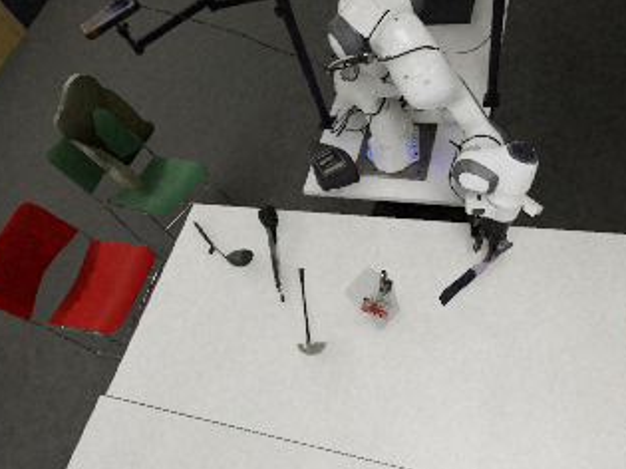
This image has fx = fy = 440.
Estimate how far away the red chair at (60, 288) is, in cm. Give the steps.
True size: about 48.1 cm
Opposite edges: (44, 327), (85, 232)
Size in pixels = sqrt((85 - 44)^2 + (327 - 232)^2) = 103 px
Distance from the camera = focal length * true size / size in pixels = 440 * 48.1 / 103 = 205.5 cm
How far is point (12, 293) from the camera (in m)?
1.859
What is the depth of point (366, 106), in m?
1.285
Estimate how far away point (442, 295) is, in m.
1.304
